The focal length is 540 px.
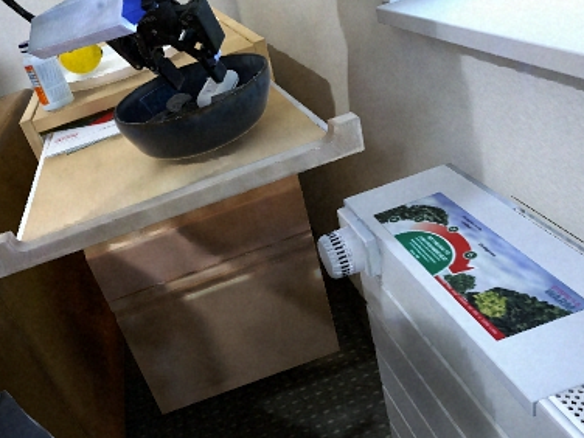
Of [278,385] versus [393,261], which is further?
[278,385]

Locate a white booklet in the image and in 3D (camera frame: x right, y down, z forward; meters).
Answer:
(103, 128), at (-0.273, -0.131, 0.748)

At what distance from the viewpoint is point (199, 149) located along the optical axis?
560 millimetres

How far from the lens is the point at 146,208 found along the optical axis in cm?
50.9

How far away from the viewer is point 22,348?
2.447 ft

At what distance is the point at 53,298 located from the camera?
89.8 cm

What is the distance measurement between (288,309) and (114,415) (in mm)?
402

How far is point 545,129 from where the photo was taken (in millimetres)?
464

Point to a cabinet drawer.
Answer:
(230,311)

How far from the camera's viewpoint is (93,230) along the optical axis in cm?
50.2

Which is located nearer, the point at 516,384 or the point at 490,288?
the point at 516,384

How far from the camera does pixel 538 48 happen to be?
40.7cm

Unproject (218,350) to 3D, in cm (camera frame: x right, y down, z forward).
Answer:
(-14.5, 25.4, 104.1)

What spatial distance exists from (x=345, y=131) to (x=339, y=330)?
0.848 m

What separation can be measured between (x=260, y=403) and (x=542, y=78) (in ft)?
3.028

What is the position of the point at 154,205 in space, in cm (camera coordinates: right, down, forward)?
(-13.4, -1.3, 51.1)

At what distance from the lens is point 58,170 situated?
2.167ft

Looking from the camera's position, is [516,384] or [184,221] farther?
[184,221]

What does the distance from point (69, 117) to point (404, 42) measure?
0.486m
